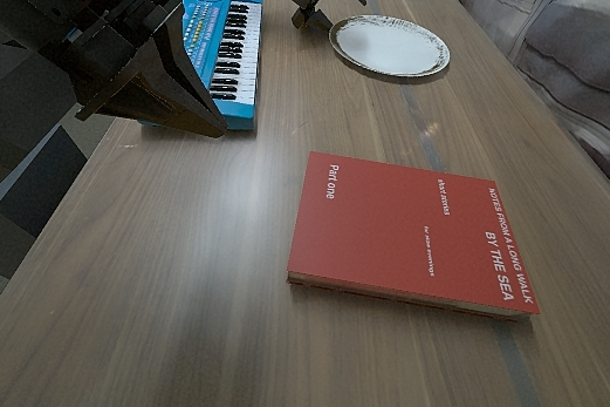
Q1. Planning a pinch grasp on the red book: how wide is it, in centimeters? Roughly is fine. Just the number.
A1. 16

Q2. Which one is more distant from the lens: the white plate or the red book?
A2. white plate

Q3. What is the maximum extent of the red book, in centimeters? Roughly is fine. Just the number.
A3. 24

